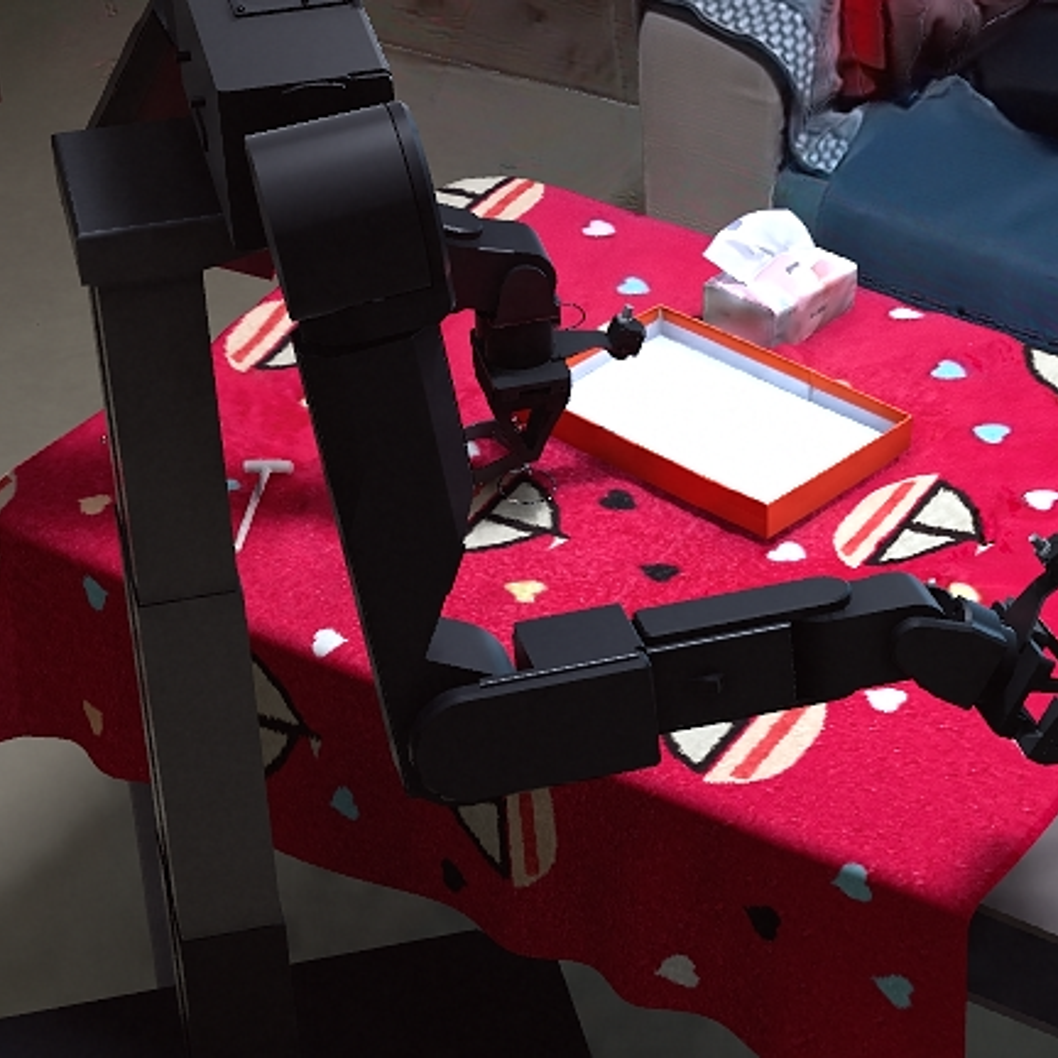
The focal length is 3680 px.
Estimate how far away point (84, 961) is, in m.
3.67
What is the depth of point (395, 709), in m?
2.42
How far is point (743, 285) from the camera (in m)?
3.30
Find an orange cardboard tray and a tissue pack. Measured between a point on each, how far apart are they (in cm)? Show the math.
Orange cardboard tray: at (674, 420), depth ~ 321.4 cm
Tissue pack: at (765, 255), depth ~ 331.9 cm
Gap in the image plane ~ 17.0 cm
Depth gap = 331.9 - 321.4 = 10.5 cm
Straight-line distance = sqrt(gap in the image plane**2 + depth gap**2) = sqrt(17.0**2 + 10.5**2) = 20.0 cm
